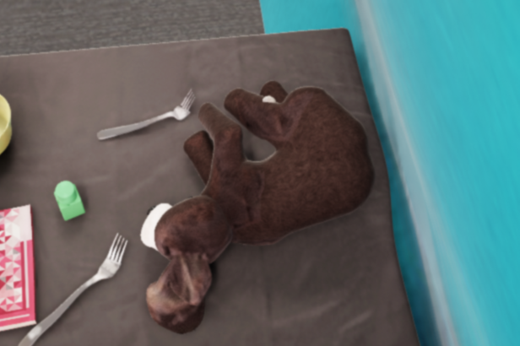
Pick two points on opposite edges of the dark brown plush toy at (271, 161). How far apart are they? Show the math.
True span: about 28.6 cm
Endpoints: (155, 248), (345, 108)
Span in the image = sqrt((345 - 155)^2 + (248 - 108)^2) = 236 px
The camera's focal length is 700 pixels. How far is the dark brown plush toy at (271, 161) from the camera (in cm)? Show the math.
Distance from the camera = focal length * true span / span in the image = 700 * 28.6 / 236 = 84.8 cm
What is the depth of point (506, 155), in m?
0.464
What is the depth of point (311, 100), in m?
0.857
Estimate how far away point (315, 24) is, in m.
1.352
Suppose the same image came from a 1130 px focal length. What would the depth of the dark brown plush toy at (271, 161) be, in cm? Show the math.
Distance from the camera = focal length * true span / span in the image = 1130 * 28.6 / 236 = 136.9 cm
